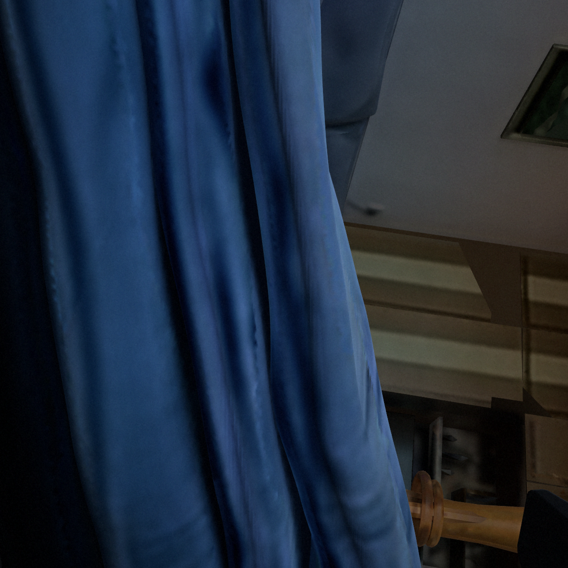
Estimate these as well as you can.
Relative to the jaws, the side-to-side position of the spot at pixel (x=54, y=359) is 2 inches to the left.
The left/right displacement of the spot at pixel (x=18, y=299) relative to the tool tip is 2 inches to the left.
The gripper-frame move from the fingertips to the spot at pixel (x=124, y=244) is 1 inch to the left, 1 inch up and 3 inches forward.
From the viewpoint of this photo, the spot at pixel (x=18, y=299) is 6 inches away.
